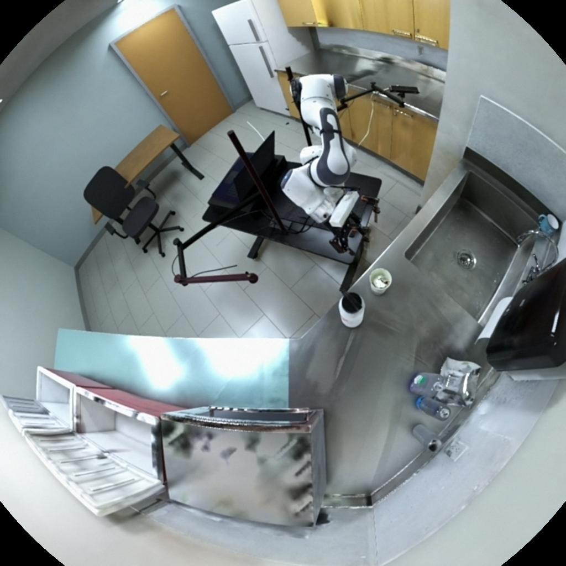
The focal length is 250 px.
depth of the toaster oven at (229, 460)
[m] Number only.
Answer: 0.625
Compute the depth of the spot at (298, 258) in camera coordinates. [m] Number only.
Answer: 2.131
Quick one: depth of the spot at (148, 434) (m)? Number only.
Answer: 1.025
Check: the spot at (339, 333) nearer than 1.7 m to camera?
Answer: Yes.
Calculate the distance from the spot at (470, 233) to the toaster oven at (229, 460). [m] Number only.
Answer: 1.677
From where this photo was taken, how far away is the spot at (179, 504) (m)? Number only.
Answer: 0.611
